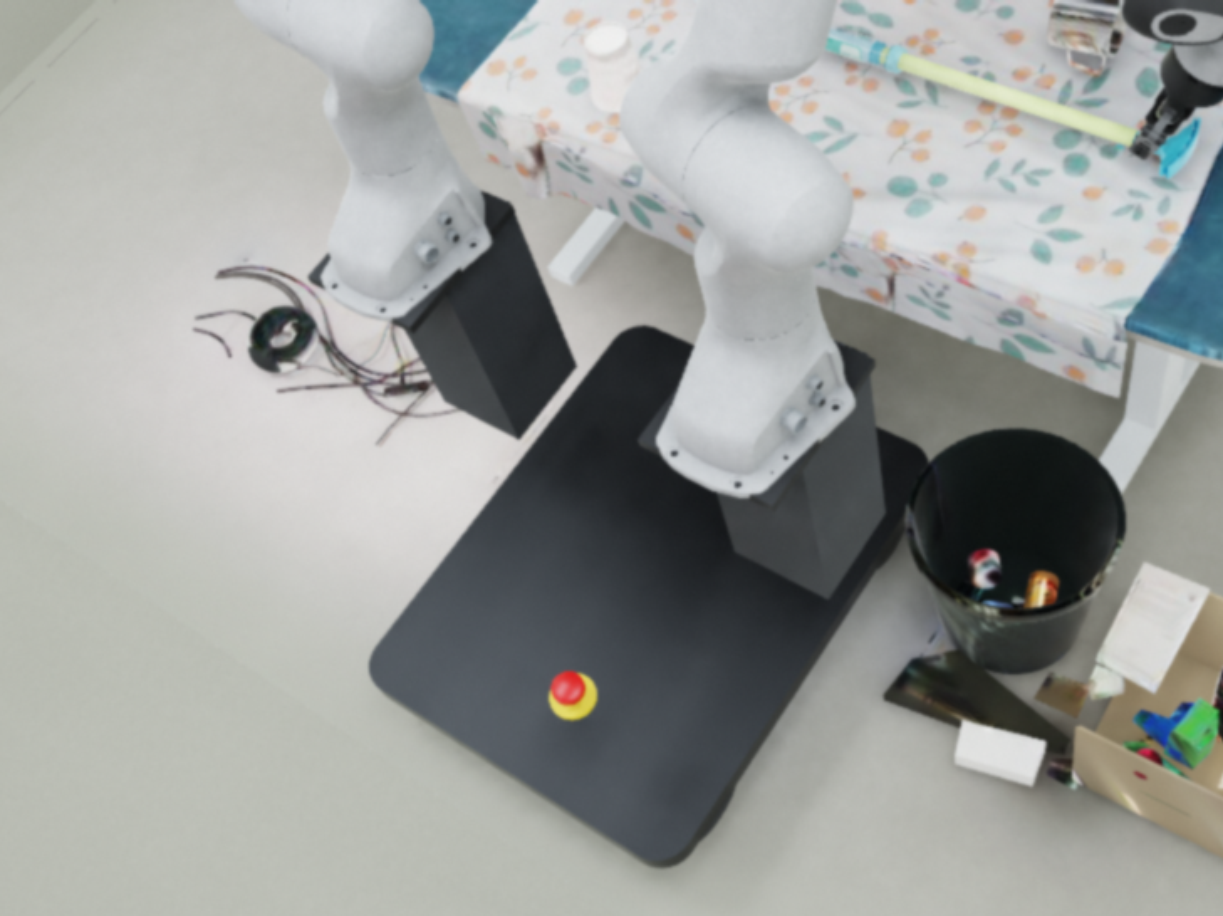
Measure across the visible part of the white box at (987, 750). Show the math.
Real size ~ 11.0 cm
Edges: (958, 743), (1040, 764)
Apparent size = sqrt((1040 - 958)**2 + (764 - 743)**2) = 85 px
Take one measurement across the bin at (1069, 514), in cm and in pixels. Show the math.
Real size ~ 32.6 cm
Edges: (953, 644), (1059, 436)
Apparent size = sqrt((1059 - 953)**2 + (644 - 436)**2) = 233 px
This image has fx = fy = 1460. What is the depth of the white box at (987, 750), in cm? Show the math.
Depth = focal length * real size / apparent size = 1460 * 11.0 / 85 = 188.9 cm
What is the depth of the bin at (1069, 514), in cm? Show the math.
Depth = focal length * real size / apparent size = 1460 * 32.6 / 233 = 204.3 cm
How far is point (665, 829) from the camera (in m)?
1.915
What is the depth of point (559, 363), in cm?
203.8
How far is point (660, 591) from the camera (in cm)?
209.4
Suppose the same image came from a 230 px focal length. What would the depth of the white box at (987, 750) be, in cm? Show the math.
Depth = focal length * real size / apparent size = 230 * 11.0 / 85 = 29.8 cm
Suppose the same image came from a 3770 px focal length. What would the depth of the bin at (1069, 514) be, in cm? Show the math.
Depth = focal length * real size / apparent size = 3770 * 32.6 / 233 = 527.5 cm
